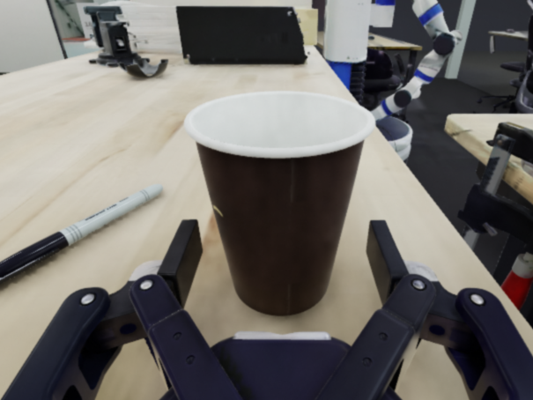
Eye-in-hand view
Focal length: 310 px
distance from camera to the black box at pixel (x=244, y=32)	33.4 inches
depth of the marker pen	8.8 inches
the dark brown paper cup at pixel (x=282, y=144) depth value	7.9 inches
